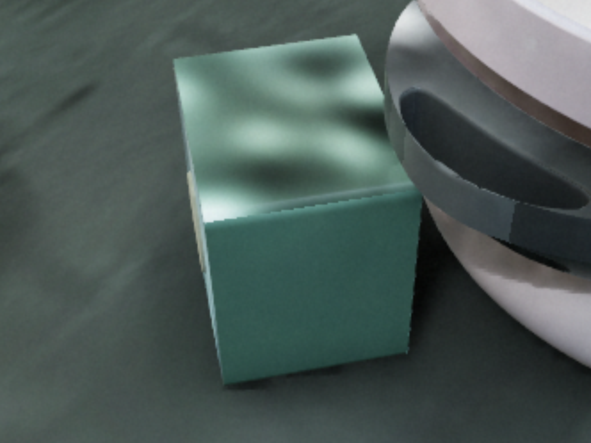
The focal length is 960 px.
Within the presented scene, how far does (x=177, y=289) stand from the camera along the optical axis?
6.50 inches

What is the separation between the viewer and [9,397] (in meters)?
0.150

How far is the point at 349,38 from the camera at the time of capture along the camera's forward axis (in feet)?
0.496

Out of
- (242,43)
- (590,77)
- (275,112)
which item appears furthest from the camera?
(242,43)

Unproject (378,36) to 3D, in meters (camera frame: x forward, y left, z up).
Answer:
(0.217, -0.019, 0.042)

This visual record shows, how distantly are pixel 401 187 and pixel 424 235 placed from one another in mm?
47

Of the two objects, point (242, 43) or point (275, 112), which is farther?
point (242, 43)

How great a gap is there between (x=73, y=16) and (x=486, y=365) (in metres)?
0.131

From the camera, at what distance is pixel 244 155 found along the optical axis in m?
0.132

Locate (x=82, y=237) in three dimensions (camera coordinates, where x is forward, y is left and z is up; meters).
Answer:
(0.174, 0.038, -0.003)

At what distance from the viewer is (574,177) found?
4.30 inches

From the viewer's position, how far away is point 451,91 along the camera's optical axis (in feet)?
0.398

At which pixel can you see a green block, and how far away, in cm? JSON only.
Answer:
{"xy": [324, 251], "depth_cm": 13.2}

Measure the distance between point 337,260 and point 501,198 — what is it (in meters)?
0.032

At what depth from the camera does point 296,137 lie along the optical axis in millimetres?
134

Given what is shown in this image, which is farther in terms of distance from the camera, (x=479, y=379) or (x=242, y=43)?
(x=242, y=43)

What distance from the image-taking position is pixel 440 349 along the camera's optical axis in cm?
15.5

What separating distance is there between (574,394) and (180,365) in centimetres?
6.1
